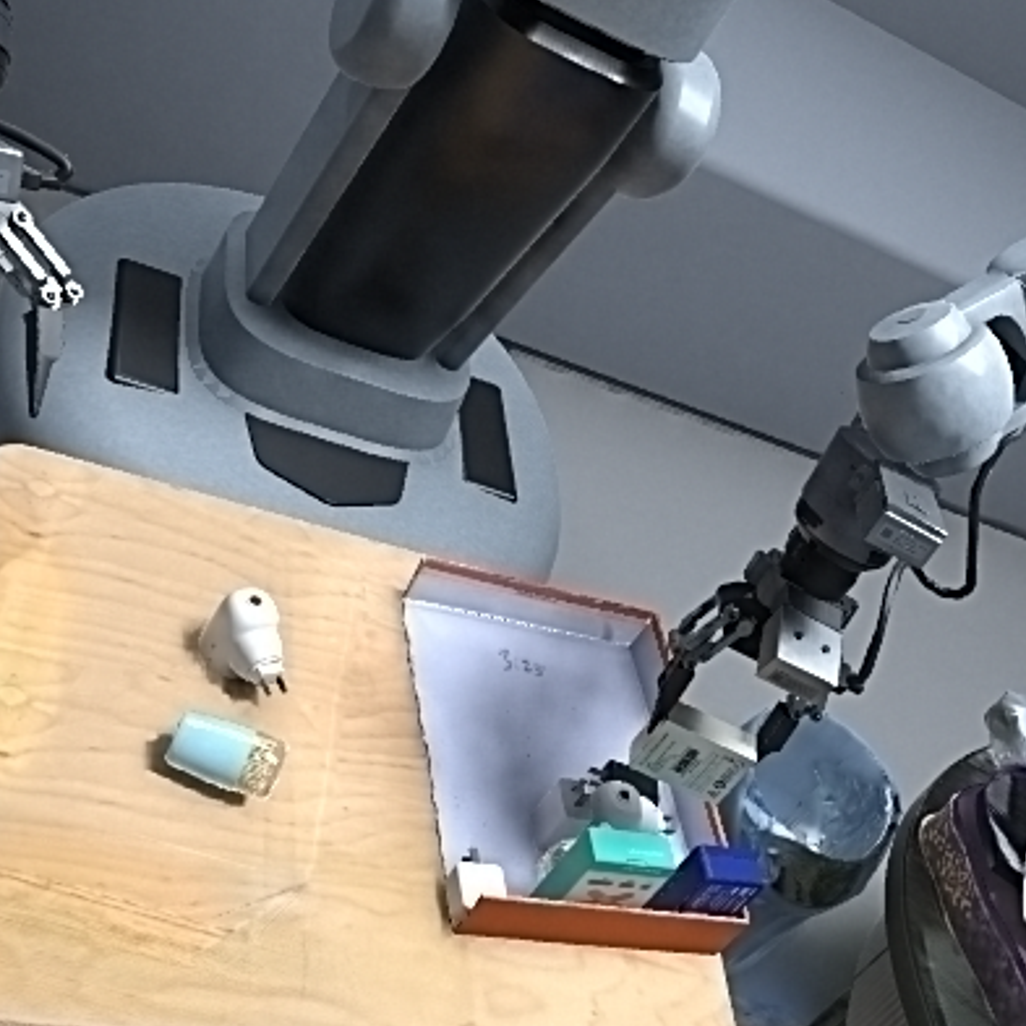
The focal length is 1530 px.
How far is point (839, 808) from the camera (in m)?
1.641
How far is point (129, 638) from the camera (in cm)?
104.4
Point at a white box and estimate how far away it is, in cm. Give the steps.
Position in the image: (693, 734)
Endpoints: (642, 728), (743, 773)
Apparent size = sqrt((743 - 642)**2 + (773 - 728)**2) = 111 px
Physical size ~ 7.6 cm
Distance from the camera = focal length * physical size / apparent size = 1530 * 7.6 / 111 = 104.8 cm
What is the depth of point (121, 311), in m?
1.376
